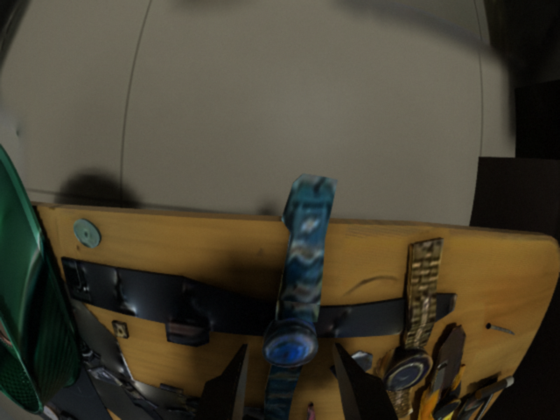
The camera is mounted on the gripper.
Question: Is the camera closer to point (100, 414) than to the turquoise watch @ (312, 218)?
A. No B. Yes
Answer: A.

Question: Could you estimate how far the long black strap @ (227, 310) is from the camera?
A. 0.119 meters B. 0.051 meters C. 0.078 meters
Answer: A.

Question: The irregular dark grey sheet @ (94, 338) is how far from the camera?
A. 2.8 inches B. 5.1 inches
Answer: B.

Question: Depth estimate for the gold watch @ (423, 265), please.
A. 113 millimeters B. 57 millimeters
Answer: A.

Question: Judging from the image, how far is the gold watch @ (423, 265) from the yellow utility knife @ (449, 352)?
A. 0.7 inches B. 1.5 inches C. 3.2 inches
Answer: C.

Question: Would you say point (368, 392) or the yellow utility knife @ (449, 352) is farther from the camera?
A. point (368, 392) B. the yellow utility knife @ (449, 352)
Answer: B.

